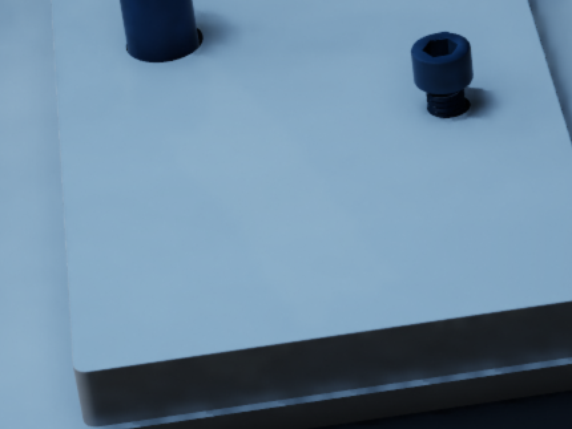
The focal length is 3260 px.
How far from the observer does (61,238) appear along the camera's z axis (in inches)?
27.09

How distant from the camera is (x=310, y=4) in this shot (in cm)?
73.0

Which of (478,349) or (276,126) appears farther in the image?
(276,126)

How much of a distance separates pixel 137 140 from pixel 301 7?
6.0 cm

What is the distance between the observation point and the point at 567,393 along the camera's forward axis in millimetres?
635

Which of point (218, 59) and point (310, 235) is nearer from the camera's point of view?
point (310, 235)

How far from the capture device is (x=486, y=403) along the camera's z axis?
63.5cm

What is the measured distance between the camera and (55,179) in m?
0.71

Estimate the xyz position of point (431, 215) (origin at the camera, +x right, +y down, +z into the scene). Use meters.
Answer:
(0.029, 0.000, 0.655)

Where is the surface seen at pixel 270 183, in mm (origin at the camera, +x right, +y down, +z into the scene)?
(-3, -6, 672)

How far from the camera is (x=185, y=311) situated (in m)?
0.64

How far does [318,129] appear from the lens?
68.7cm

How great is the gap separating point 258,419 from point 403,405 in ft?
0.09

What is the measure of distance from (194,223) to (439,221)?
5.0cm

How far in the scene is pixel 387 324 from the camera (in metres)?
0.63

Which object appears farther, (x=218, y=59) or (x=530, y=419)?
(x=218, y=59)

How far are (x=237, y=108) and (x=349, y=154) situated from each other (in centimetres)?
3.3

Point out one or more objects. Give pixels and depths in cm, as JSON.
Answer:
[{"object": "blue peg", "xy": [149, 12], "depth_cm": 71.1}]
